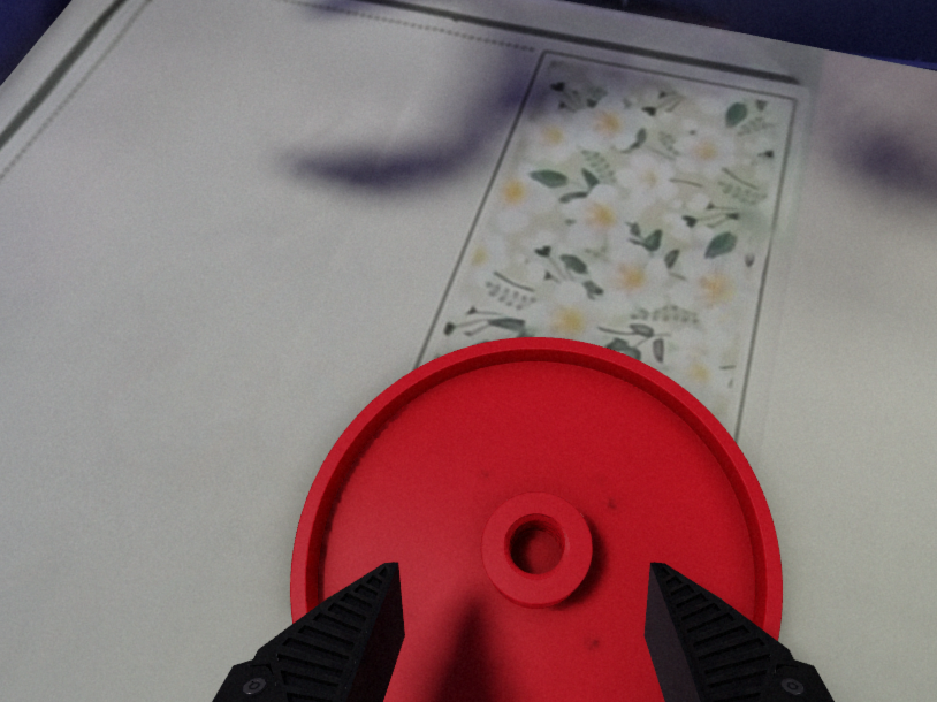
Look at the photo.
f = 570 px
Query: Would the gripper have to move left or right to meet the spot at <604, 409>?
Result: right
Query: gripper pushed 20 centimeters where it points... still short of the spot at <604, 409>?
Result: nope
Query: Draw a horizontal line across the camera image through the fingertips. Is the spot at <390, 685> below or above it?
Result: below
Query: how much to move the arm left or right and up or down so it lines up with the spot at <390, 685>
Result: 5 centimeters left / 6 centimeters down
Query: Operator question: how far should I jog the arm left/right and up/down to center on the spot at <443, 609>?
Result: 3 centimeters left / 4 centimeters down
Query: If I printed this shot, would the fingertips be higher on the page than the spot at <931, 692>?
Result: yep
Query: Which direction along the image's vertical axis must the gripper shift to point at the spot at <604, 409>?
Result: up
